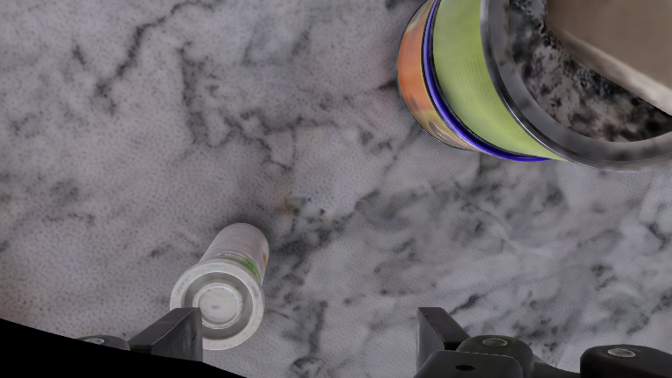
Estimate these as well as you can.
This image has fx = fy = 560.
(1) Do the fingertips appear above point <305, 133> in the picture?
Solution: no
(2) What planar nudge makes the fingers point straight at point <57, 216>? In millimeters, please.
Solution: left by 133 mm / up by 27 mm
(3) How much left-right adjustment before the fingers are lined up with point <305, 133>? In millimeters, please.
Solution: left by 8 mm
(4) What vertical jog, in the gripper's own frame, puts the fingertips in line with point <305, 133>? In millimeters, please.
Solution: up by 69 mm
